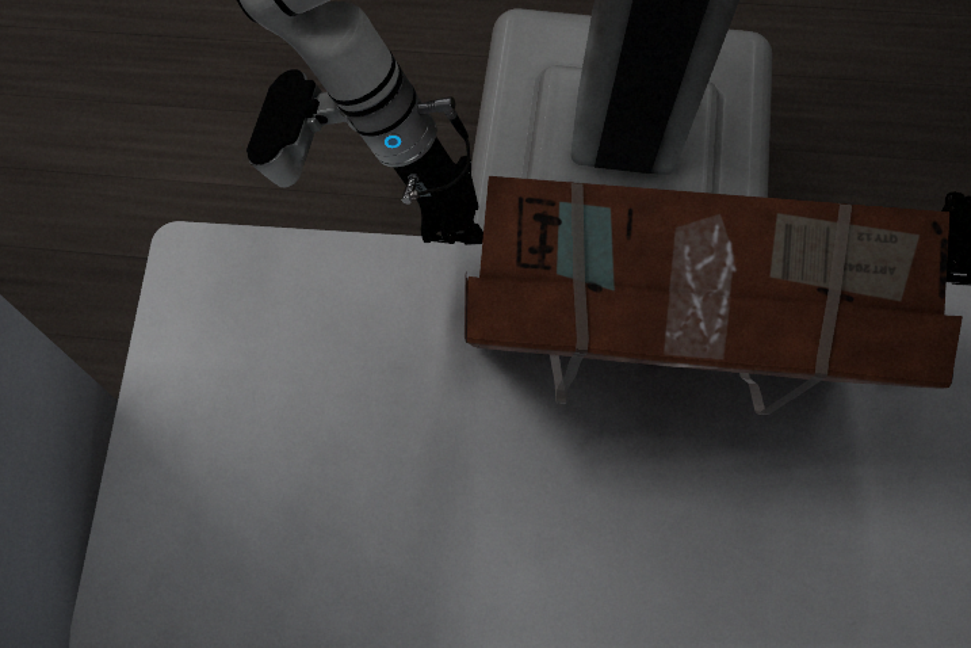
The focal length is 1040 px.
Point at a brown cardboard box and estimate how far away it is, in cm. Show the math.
Pixel: (805, 293)
Endpoints: (464, 284), (961, 323)
Size in the image = sqrt((961 - 464)**2 + (323 - 284)**2) = 499 px
Actual size ~ 39.8 cm
Distance from the camera = focal length * actual size / size in the image = 1040 * 39.8 / 499 = 82.9 cm
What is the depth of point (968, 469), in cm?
107.9
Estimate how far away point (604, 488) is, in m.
1.096
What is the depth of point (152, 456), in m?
1.144
